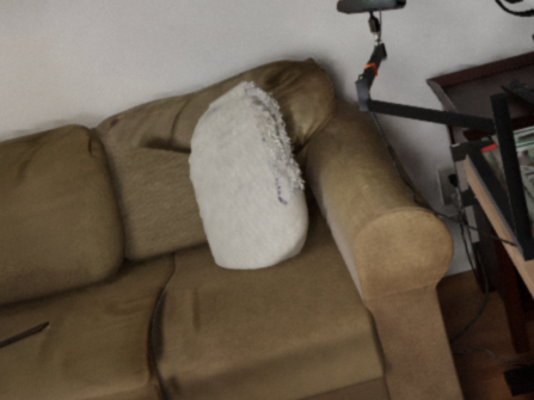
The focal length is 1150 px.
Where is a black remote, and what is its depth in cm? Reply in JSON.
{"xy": [521, 93], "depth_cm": 296.8}
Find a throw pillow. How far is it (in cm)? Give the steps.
Pixel: (226, 182)
Endpoints: (224, 94), (270, 266)
Apparent span = sqrt((270 - 224)**2 + (266 - 94)**2) = 178 px
Real span ~ 45.5 cm
Depth = focal length * real span / apparent span = 1150 * 45.5 / 178 = 294.0 cm
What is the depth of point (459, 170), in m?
2.56
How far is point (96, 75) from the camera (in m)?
3.28
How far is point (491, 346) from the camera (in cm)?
315.5
